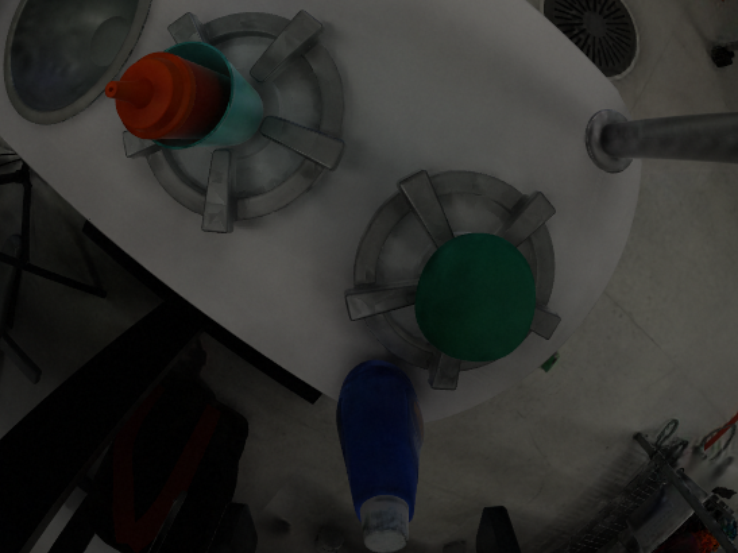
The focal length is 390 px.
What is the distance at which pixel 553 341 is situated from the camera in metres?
0.259

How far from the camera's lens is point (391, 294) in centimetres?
22.1

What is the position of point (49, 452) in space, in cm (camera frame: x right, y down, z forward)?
(-30.5, 16.6, 25.4)

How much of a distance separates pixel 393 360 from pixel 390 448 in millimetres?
88

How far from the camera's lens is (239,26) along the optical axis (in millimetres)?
190

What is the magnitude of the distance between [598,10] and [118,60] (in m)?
0.829

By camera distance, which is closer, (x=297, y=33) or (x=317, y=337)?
(x=297, y=33)

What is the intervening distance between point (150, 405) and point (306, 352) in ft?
1.721

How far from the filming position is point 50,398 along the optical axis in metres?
0.299

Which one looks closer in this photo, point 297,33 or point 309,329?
point 297,33

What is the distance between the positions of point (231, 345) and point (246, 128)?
1.973 feet

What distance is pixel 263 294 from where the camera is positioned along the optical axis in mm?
247

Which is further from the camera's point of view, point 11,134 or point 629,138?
point 11,134

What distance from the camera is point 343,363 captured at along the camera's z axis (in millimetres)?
261

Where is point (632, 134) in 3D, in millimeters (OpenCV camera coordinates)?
(154, -84, 181)

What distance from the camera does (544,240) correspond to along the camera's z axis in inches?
8.95

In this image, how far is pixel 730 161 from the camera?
0.115m
